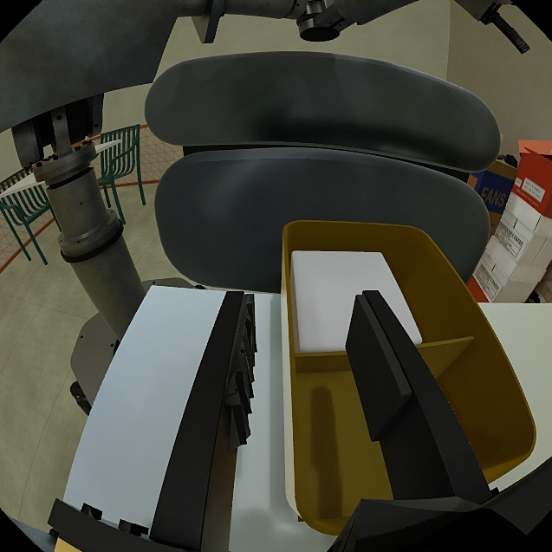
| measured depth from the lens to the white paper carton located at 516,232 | 715 millimetres |
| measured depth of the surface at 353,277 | 186 millimetres |
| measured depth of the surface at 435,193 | 401 millimetres |
